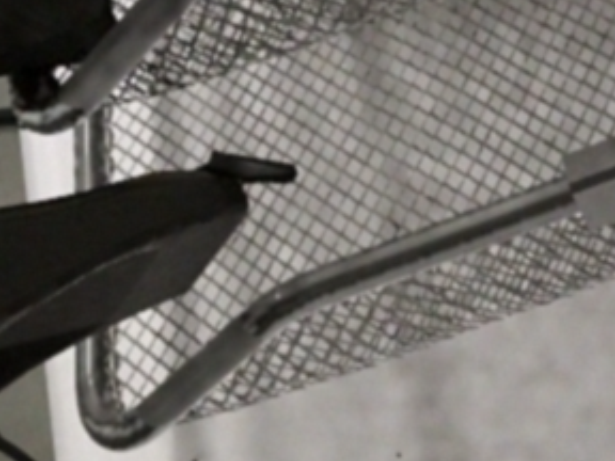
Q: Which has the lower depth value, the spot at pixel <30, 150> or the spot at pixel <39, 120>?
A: the spot at pixel <39, 120>
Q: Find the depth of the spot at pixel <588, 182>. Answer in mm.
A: 348 mm
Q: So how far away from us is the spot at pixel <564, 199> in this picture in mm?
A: 352 mm
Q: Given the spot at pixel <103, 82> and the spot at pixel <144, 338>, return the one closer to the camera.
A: the spot at pixel <103, 82>
